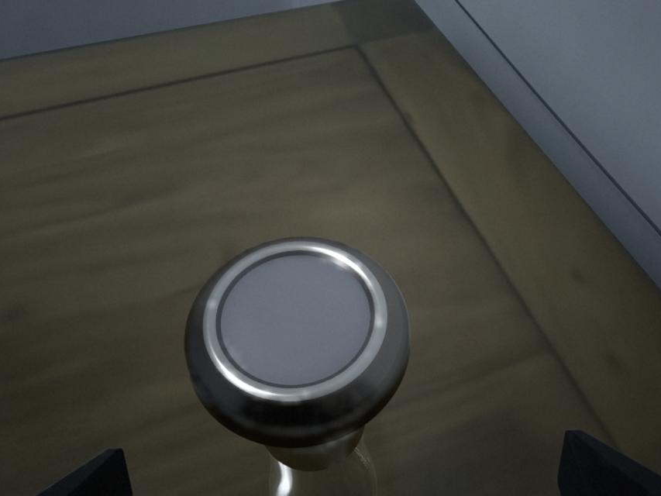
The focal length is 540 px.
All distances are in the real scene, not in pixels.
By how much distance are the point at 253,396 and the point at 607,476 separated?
0.256ft

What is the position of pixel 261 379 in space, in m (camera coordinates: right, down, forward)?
(-0.017, 0.033, 0.134)

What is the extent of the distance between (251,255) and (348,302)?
0.106ft

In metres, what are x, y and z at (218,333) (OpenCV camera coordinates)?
(-0.030, 0.023, 0.142)

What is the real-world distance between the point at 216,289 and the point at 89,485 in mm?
64

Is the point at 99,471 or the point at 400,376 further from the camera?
the point at 400,376

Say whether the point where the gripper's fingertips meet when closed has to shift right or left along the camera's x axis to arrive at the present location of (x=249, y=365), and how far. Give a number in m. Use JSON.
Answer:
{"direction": "left", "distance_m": 0.023}

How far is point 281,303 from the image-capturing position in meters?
0.148

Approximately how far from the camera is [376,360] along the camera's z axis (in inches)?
5.35

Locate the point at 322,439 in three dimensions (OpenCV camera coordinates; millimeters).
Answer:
(-2, 48, 133)

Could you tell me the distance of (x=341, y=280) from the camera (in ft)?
0.499

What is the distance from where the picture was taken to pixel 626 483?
0.271ft

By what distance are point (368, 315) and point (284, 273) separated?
2.7 centimetres

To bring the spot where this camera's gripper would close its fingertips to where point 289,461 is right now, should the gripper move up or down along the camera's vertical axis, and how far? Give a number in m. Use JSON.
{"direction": "down", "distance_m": 0.029}

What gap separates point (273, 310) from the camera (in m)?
0.147

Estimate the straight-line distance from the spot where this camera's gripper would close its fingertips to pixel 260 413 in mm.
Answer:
29

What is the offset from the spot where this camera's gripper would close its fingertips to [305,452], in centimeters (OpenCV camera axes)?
(-1.0, 2.0, 5.8)

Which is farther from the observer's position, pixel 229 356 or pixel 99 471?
pixel 229 356

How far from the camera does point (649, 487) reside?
0.079 metres

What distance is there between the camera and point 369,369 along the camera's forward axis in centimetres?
13.5

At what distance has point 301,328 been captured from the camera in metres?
0.143

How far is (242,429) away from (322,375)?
0.93 inches

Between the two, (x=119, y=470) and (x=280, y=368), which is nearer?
(x=119, y=470)

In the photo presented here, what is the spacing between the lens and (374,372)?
135 mm
